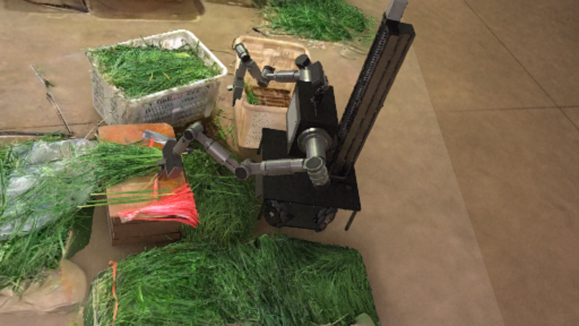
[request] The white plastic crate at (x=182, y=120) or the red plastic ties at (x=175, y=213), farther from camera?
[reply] white plastic crate
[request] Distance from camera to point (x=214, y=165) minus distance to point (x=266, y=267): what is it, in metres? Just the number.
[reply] 0.42
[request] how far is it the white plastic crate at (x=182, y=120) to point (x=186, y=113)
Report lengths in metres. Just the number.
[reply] 0.13
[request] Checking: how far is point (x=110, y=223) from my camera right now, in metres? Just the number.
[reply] 2.74
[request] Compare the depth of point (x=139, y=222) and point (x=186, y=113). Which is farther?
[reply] point (x=186, y=113)
